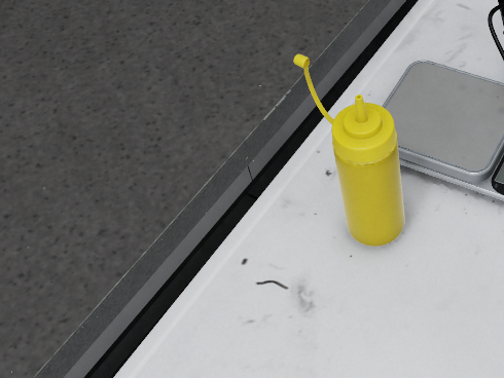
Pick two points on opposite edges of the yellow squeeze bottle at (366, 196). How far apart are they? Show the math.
Actual size ≈ 6.1 cm
Edges: (342, 199), (402, 192)
Apparent size = sqrt((402 - 342)^2 + (199 - 192)^2) = 60 px
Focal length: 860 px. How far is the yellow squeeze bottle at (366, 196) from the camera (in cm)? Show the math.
Depth = focal length * actual size / apparent size = 860 * 6.1 / 60 = 87.4 cm
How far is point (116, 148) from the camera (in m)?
0.914
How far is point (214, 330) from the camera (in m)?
0.877
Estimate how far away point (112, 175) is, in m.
0.892
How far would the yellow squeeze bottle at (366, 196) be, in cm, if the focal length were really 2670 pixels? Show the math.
Depth = focal length * actual size / apparent size = 2670 * 6.1 / 60 = 271.4 cm
